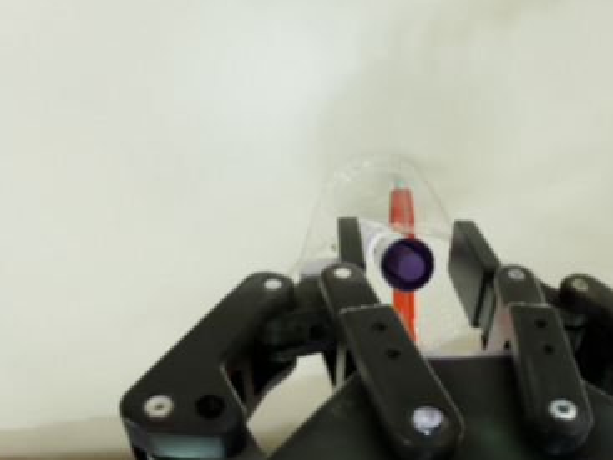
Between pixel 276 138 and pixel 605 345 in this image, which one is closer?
pixel 605 345

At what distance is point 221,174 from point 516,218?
0.174 meters

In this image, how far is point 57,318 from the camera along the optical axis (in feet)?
1.209

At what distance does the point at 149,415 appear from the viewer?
79mm

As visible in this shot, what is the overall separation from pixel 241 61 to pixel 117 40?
59 mm

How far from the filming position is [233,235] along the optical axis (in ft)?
0.949

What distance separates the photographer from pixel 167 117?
0.231 meters

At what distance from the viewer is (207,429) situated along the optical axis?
7.7 cm

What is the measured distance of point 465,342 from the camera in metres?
0.370

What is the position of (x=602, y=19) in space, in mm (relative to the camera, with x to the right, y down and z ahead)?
(135, -98, 179)

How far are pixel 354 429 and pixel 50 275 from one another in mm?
316

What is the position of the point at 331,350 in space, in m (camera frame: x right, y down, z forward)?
(0.007, 0.033, 0.129)

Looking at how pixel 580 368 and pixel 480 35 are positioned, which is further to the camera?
pixel 480 35

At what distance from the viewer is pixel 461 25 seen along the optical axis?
0.191 m

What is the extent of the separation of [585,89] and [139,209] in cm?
25.5

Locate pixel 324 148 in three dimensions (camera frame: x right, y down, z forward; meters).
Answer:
(0.009, -0.041, 0.242)

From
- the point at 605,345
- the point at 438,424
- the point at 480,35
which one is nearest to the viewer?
the point at 438,424

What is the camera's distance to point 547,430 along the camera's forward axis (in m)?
0.070

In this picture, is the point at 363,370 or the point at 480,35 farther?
the point at 480,35

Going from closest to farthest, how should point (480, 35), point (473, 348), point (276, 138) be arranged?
point (480, 35) → point (276, 138) → point (473, 348)

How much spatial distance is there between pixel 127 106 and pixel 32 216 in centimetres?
11.9

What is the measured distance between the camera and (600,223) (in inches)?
10.67

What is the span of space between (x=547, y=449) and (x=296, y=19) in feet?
0.602
